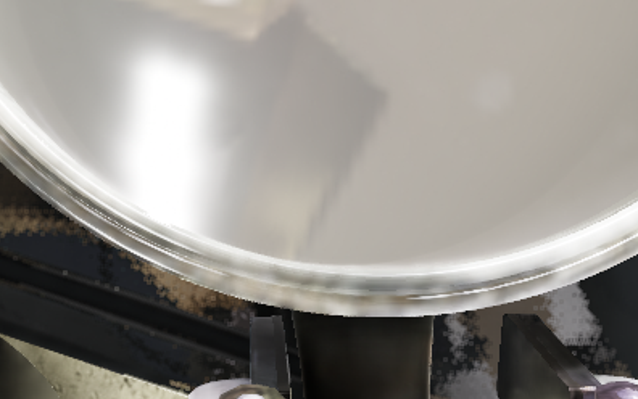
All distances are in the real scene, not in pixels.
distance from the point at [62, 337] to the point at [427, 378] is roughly 12.4 centimeters
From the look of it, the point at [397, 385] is 13.6 centimeters from the camera.
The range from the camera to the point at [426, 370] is 14.0 centimeters.
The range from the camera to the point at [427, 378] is 14.0 centimeters.
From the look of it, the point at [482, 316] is 23.2 centimeters from the camera.
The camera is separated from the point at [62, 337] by 21.3 centimeters.
